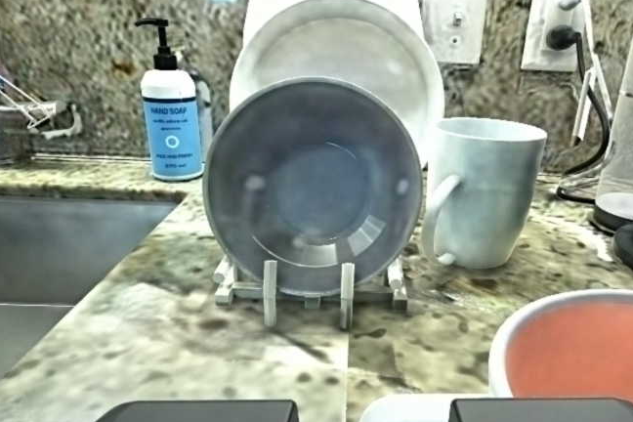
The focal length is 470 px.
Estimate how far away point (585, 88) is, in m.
0.509
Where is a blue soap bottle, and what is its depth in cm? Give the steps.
Position in the image: (174, 157)
Endpoints: (161, 18), (177, 180)
Size in pixels = sqrt((177 - 161)^2 + (180 - 18)^2) = 163 px
True size: about 18.3 cm
Distance = focal length * true size / size in pixels = 470 * 18.3 / 163 = 52.8 cm
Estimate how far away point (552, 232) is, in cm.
48.1
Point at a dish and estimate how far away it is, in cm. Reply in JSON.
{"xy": [283, 200], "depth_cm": 35.6}
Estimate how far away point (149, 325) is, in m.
0.306
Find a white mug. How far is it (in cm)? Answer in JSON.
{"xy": [479, 153], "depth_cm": 35.0}
